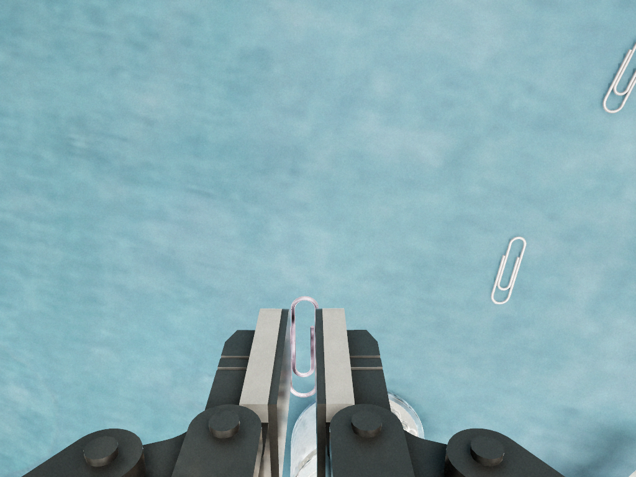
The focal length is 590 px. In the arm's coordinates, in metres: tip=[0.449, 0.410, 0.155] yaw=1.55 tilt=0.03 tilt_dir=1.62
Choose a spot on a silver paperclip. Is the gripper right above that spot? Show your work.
Silver paperclip: pixel (621, 72)
Where the gripper would land: (301, 222)
Error right in the picture ~ 0.108 m
Error up in the picture ~ 0.053 m
Picture right, in the arm's axes = (cos(yaw), sin(yaw)) = (cos(1.55), sin(1.55)) = (0.021, 1.000)
Picture up, in the arm's axes = (-sin(yaw), cos(yaw)) = (-1.000, 0.021)
Move = error right * picture right + error up * picture up = 0.108 * (0.021, 1.000) + 0.053 * (-1.000, 0.021) = (-0.051, 0.109) m
Goal = tip + move = (0.449, 0.410) + (-0.051, 0.109) = (0.398, 0.519) m
Distance to move = sqrt((-0.051)**2 + 0.109**2) = 0.120 m
Lined up (within 0.02 m)? 0.120 >= 0.02, so no
